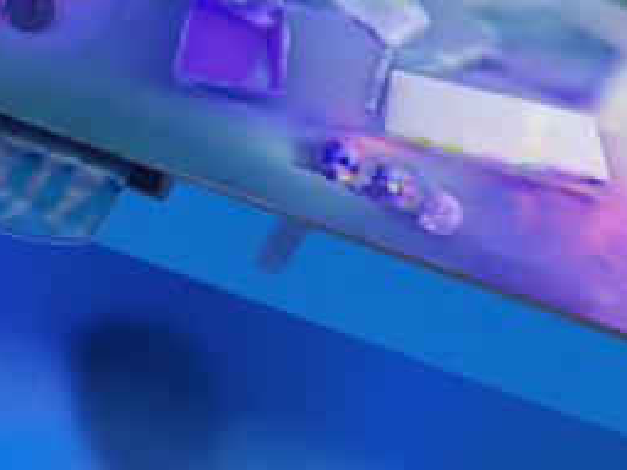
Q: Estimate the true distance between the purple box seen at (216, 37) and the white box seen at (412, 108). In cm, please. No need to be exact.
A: 23 cm
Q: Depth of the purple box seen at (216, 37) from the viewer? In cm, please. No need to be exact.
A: 202 cm
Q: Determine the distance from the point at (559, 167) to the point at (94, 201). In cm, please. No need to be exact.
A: 52 cm
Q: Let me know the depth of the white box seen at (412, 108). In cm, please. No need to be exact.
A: 202 cm
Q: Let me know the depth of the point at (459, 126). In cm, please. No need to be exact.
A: 203 cm
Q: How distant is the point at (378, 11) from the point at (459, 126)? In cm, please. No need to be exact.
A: 16 cm
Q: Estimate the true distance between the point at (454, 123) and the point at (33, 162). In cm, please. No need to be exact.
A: 47 cm
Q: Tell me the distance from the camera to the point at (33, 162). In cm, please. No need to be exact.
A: 198 cm
